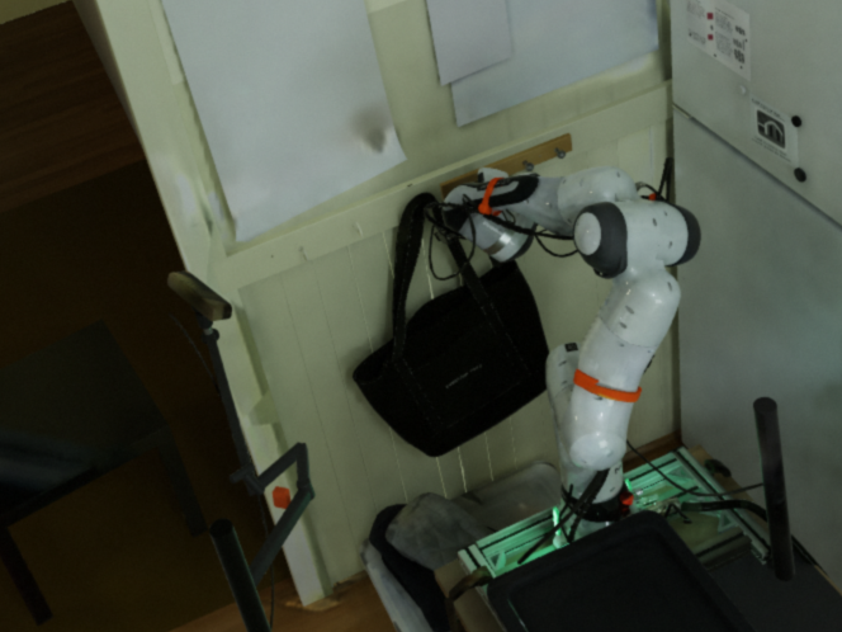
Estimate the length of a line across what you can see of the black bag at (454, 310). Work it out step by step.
Real size: about 45.8 cm
Edges: (353, 378), (519, 268)
Size in pixels = sqrt((519 - 353)^2 + (378 - 268)^2) = 199 px
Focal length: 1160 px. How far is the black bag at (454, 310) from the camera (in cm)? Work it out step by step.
Depth = focal length * real size / size in pixels = 1160 * 45.8 / 199 = 267.0 cm
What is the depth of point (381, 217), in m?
2.52
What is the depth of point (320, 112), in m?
2.31
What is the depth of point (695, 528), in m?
2.19
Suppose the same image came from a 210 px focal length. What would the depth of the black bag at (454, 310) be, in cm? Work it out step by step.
Depth = focal length * real size / size in pixels = 210 * 45.8 / 199 = 48.3 cm
